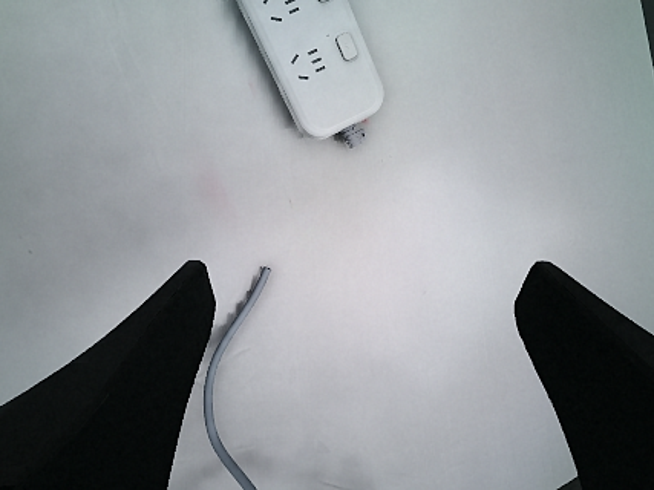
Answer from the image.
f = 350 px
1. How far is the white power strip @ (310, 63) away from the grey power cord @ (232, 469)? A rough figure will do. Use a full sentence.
The grey power cord @ (232, 469) lies at a distance from the white power strip @ (310, 63) of about 30cm.
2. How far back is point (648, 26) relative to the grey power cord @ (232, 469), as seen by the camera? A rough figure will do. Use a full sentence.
Point (648, 26) is farther from the camera than the grey power cord @ (232, 469) by 52cm.
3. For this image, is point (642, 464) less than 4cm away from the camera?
Nope.
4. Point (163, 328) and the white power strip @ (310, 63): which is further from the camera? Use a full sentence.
Checking point (163, 328) against the white power strip @ (310, 63), the farther from the camera turns out to be the white power strip @ (310, 63).
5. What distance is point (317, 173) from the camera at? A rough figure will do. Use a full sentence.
The depth of point (317, 173) is 30cm.
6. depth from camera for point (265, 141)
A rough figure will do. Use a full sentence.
From the viewpoint of this photo, point (265, 141) is 29cm away.
